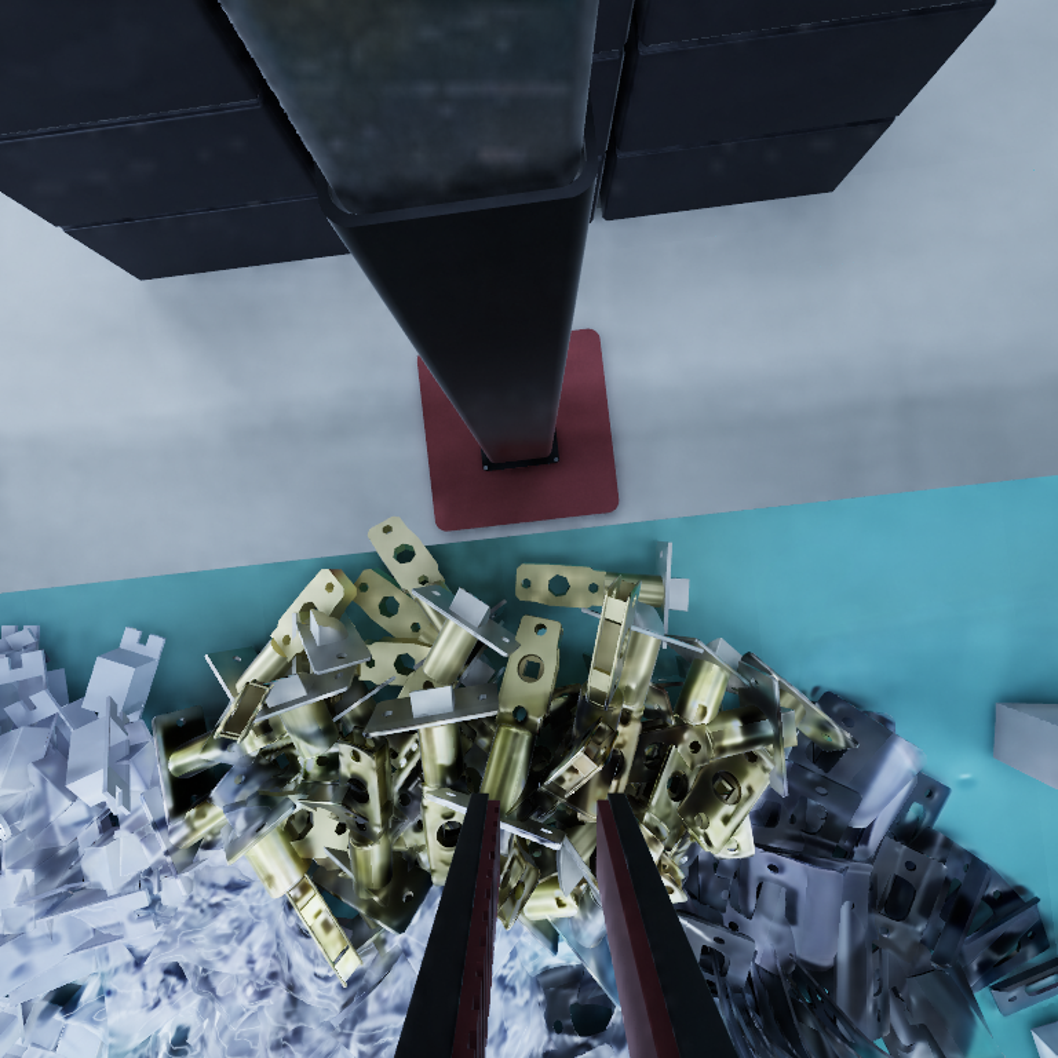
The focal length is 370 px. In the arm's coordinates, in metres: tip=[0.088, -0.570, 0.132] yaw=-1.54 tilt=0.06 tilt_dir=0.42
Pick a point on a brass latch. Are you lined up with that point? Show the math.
Brass latch: at (419, 711)
Going straight down, the gripper lands at: (543, 704)
Error right in the picture ≈ -0.055 m
Error up in the picture ≈ 0.000 m
Picture right, in the arm's axes = (cos(yaw), sin(yaw)) = (cos(-1.54), sin(-1.54)) = (0.031, -1.000)
Picture up, in the arm's axes = (-sin(yaw), cos(yaw)) = (1.000, 0.031)
Move = error right × picture right + error up × picture up = -0.055 × (0.031, -1.000) + 0.000 × (1.000, 0.031) = (-0.002, 0.055) m
Goal = tip + move = (0.088, -0.570) + (-0.002, 0.055) = (0.086, -0.515) m
Length of the move = √((-0.002)² + 0.055²) = 0.055 m
Lined up (within 0.02 m)? 0.055 ≥ 0.02, so no
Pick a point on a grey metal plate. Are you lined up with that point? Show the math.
Grey metal plate: at (740, 952)
Going straight down, the gripper lands at: (543, 704)
Error right in the picture ≈ 0.100 m
Error up in the picture ≈ -0.133 m
Picture right, in the arm's axes = (cos(yaw), sin(yaw)) = (cos(-1.54), sin(-1.54)) = (0.031, -1.000)
Picture up, in the arm's axes = (-sin(yaw), cos(yaw)) = (1.000, 0.031)
Move = error right × picture right + error up × picture up = 0.100 × (0.031, -1.000) + (-0.133) × (1.000, 0.031) = (-0.130, -0.104) m
Goal = tip + move = (0.088, -0.570) + (-0.130, -0.104) = (-0.042, -0.674) m
Length of the move = √((-0.130)² + (-0.104)²) = 0.166 m
Lined up (within 0.02 m)? 0.166 ≥ 0.02, so no
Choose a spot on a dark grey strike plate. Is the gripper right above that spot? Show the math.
Dark grey strike plate: at (942, 1006)
Going straight down, the gripper lands at: (543, 704)
Error right in the picture ≈ 0.227 m
Error up in the picture ≈ -0.190 m
Picture right, in the arm's axes = (cos(yaw), sin(yaw)) = (cos(-1.54), sin(-1.54)) = (0.031, -1.000)
Picture up, in the arm's axes = (-sin(yaw), cos(yaw)) = (1.000, 0.031)
Move = error right × picture right + error up × picture up = 0.227 × (0.031, -1.000) + (-0.190) × (1.000, 0.031) = (-0.183, -0.233) m
Goal = tip + move = (0.088, -0.570) + (-0.183, -0.233) = (-0.095, -0.803) m
Length of the move = √((-0.183)² + (-0.233)²) = 0.296 m
Lined up (within 0.02 m)? 0.296 ≥ 0.02, so no
